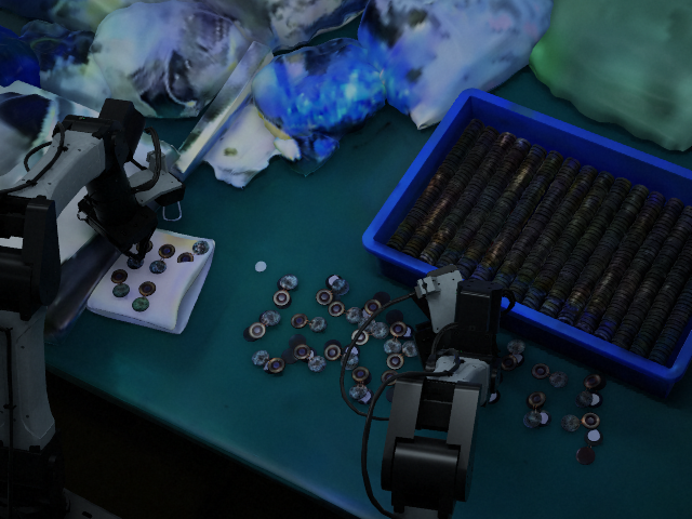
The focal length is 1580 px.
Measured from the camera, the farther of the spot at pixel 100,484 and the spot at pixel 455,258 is the spot at pixel 100,484.
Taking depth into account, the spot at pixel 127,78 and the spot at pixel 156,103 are 0.2 ft apart.
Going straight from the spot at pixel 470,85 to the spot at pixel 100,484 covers 2.9 ft.
